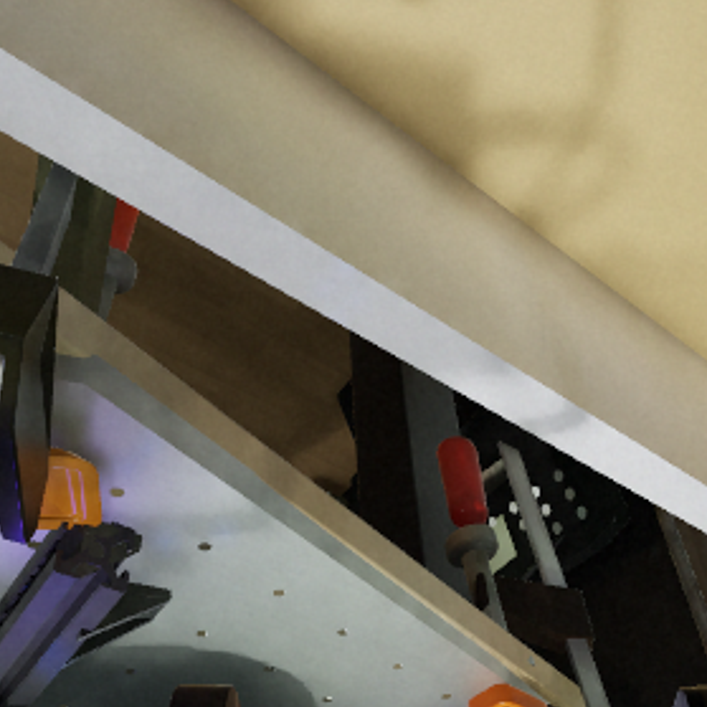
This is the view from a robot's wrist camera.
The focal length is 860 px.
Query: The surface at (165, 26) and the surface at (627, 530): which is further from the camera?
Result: Checking the surface at (165, 26) against the surface at (627, 530), the farther from the camera turns out to be the surface at (627, 530).
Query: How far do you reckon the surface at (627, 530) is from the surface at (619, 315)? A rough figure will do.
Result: The segment joining the surface at (627, 530) and the surface at (619, 315) has a length of 0.71 meters.
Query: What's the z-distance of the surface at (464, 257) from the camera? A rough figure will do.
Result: The distance between the lens and the surface at (464, 257) is 0.31 meters.
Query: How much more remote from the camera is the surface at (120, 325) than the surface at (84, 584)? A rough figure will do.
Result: Along the viewing axis, the surface at (120, 325) lies beyond the surface at (84, 584) by 1.08 meters.
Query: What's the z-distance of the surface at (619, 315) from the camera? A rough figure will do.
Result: The surface at (619, 315) sits 0.38 meters from the camera.
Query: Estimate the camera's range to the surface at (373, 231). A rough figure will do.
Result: Seen from the camera, the surface at (373, 231) lies at a depth of 0.27 meters.
